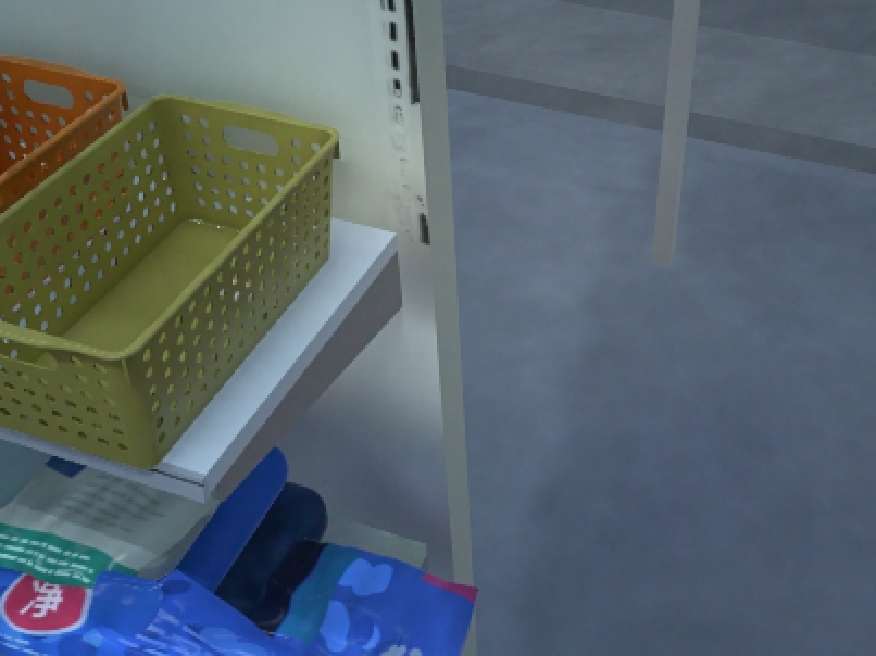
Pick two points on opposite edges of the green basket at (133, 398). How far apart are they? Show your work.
True span ~ 19.6 cm
Opposite edges: (71, 160), (235, 371)
Apparent span = sqrt((235 - 71)**2 + (371 - 160)**2) = 267 px
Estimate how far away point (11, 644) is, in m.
1.00
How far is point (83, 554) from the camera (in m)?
1.00
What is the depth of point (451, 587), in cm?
111.8
